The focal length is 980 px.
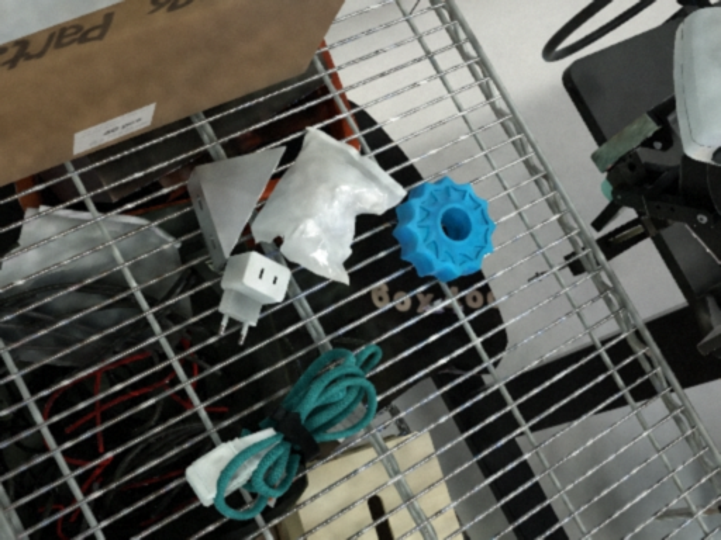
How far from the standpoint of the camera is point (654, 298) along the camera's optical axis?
1735mm

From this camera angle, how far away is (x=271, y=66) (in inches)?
30.38

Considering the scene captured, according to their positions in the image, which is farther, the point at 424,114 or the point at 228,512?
the point at 424,114

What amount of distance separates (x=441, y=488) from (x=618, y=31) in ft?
3.97

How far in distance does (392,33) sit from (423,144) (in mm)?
211

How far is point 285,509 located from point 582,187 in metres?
1.11

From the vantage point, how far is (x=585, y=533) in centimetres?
79.6

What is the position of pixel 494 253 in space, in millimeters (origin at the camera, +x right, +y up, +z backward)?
(227, 27, -1655)

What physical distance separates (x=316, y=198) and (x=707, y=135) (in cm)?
41.7

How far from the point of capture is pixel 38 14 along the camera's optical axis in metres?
0.47

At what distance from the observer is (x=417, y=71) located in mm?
1709

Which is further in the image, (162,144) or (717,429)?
(717,429)

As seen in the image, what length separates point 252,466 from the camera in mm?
672

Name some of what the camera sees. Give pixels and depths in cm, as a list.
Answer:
- blue scalloped ring (455,211): 80.1 cm
- white power outlet adapter (245,273): 71.7 cm
- white packet (316,189): 76.6 cm
- grey triangular block (218,207): 72.9 cm
- teal bundled cord (342,415): 72.8 cm

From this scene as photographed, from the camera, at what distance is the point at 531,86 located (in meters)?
1.78

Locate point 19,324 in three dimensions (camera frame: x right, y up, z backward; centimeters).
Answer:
(-28.0, -4.4, -80.3)

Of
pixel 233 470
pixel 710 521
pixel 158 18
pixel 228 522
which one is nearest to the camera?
pixel 158 18

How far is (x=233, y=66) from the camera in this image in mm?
729
